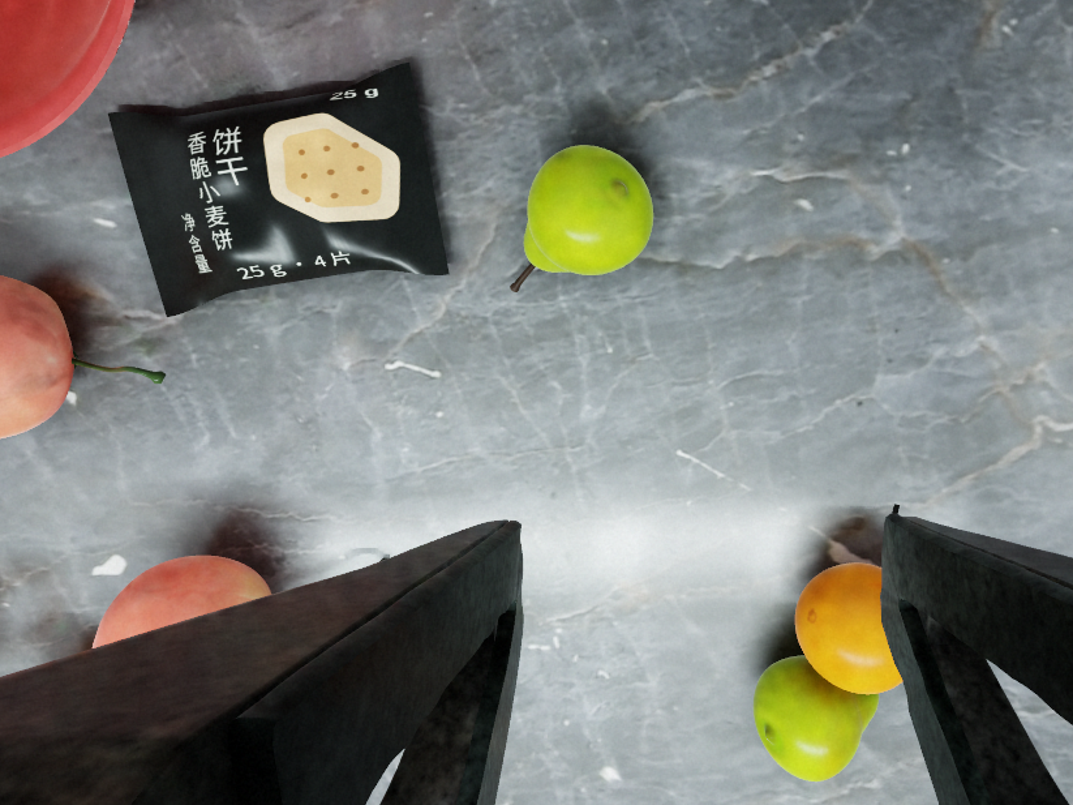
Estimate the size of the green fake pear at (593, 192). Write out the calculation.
Real size ≈ 3.0 cm
Edge pixels: (577, 273), (603, 148)
Size in pixels = √((603 − 577)² + (273 − 148)²) = 128 px
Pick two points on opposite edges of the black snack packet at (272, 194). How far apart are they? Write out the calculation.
Real size ≈ 8.1 cm
Edge pixels: (137, 217), (430, 168)
Size in pixels = √((430 − 137)² + (217 − 168)²) = 297 px
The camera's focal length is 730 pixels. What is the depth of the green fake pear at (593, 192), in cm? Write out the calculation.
Depth = focal length × real size / size in pixels = 730 × 3.0 / 128 = 17.1 cm
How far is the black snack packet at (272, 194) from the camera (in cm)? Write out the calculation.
Depth = focal length × real size / size in pixels = 730 × 8.1 / 297 = 19.9 cm
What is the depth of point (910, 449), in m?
0.20
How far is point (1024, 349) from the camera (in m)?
0.19
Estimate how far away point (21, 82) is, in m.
0.15
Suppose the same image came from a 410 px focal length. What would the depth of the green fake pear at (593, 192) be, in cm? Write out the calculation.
Depth = focal length × real size / size in pixels = 410 × 3.0 / 128 = 9.6 cm
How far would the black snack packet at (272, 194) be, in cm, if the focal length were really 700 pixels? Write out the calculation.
Depth = focal length × real size / size in pixels = 700 × 8.1 / 297 = 19.1 cm
